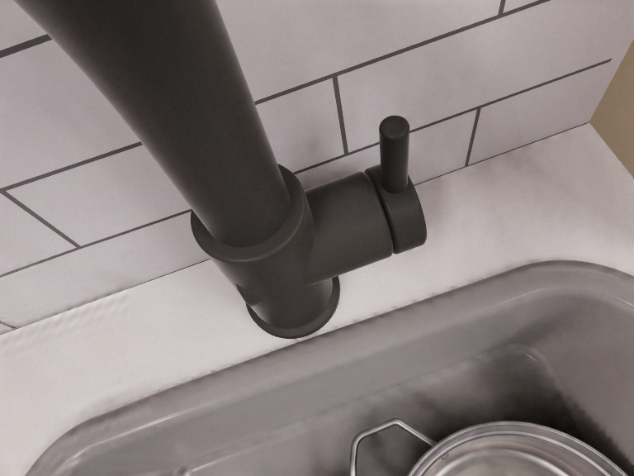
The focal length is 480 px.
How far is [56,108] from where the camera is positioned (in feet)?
0.380

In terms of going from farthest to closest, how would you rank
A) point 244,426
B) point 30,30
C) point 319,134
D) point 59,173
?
point 244,426
point 319,134
point 59,173
point 30,30

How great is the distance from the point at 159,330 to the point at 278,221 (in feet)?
0.307

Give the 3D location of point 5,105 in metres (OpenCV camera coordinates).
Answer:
(-0.072, -0.031, 0.111)

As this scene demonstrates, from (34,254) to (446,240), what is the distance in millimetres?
147

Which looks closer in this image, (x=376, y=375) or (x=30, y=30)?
(x=30, y=30)

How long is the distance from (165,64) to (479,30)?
103mm

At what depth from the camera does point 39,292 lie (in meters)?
0.181

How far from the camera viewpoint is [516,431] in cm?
18.8

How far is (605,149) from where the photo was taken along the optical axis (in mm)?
195

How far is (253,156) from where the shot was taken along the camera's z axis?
0.098 m

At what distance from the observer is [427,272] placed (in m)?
0.182

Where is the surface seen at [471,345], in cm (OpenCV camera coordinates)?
(6.5, 4.5, 20.3)

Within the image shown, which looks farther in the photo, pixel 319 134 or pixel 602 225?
pixel 602 225

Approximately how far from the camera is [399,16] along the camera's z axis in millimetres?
125

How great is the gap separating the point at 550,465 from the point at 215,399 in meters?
0.143

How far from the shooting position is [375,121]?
6.18 inches

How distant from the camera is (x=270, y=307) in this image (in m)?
0.153

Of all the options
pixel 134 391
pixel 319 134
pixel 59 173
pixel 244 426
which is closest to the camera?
pixel 59 173

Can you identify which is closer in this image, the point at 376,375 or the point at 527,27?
the point at 527,27

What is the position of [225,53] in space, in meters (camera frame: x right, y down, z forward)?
(-0.015, -0.030, 0.078)

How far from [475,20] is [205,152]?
0.091 metres

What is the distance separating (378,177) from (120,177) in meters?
0.077
